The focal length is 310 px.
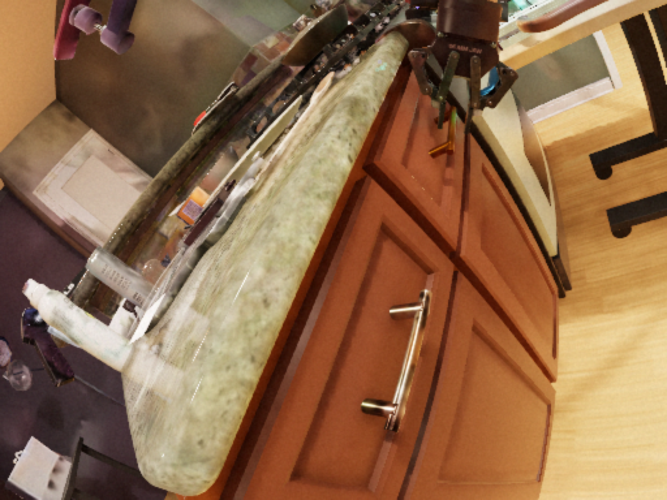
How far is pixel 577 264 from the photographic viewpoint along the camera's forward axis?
822mm

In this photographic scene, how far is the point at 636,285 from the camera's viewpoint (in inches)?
24.07

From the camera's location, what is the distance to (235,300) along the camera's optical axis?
0.152 metres

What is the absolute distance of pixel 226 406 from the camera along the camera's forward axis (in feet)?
0.430

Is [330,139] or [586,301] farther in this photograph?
[586,301]

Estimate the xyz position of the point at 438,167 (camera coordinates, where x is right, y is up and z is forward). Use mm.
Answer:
(133, 105, 372)

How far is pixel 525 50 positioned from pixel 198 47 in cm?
130.6

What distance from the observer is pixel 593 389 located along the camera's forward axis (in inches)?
22.68

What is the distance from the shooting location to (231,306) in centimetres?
15.0

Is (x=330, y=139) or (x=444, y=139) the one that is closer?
(x=330, y=139)

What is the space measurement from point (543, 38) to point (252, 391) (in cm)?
58.1

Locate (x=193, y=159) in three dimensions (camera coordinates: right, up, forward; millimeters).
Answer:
(-394, 255, 794)

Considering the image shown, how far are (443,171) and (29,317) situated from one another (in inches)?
28.24

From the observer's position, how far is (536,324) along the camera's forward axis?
1.745ft

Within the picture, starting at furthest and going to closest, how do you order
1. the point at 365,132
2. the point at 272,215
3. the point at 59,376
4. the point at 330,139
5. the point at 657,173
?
the point at 657,173, the point at 59,376, the point at 365,132, the point at 330,139, the point at 272,215

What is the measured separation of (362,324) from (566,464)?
2.661 feet

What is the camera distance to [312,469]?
175 mm
